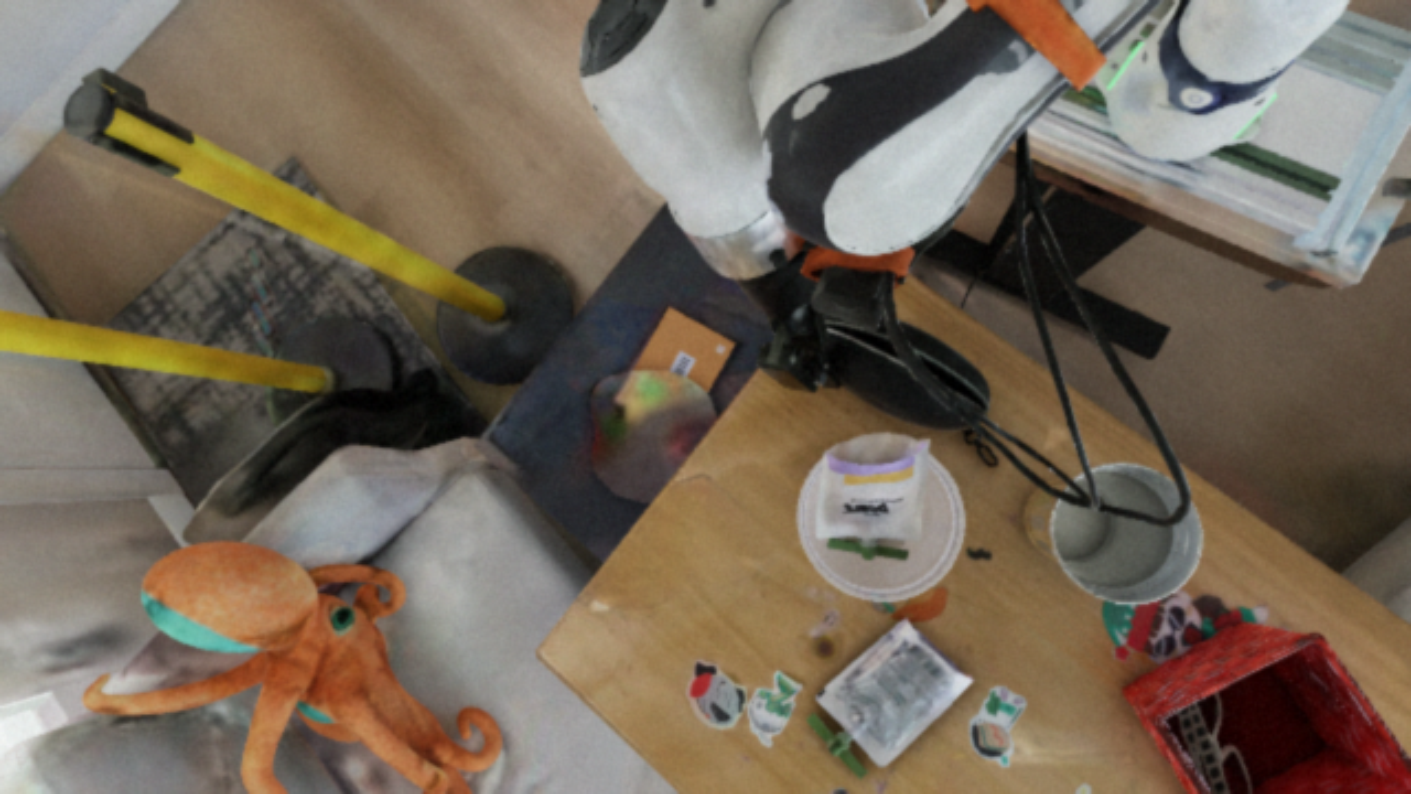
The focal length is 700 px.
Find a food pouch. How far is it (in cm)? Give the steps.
Location: (896, 473)
Endpoints: (820, 483), (923, 494)
Apparent size = √((923 - 820)² + (494 - 483)²) = 104 px
Actual size ≈ 7.4 cm
Distance = focal length · actual size / apparent size = 700 · 7.4 / 104 = 49.8 cm
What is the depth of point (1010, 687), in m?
0.601
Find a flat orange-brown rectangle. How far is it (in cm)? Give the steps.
Location: (680, 345)
Endpoints: (650, 337), (717, 374)
Apparent size = √((717 - 650)² + (374 - 337)²) = 77 px
Actual size ≈ 13.7 cm
Distance = focal length · actual size / apparent size = 700 · 13.7 / 77 = 124.5 cm
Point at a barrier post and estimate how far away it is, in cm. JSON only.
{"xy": [494, 292], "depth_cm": 167.9}
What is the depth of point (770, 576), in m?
0.645
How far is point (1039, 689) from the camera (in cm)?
59.7
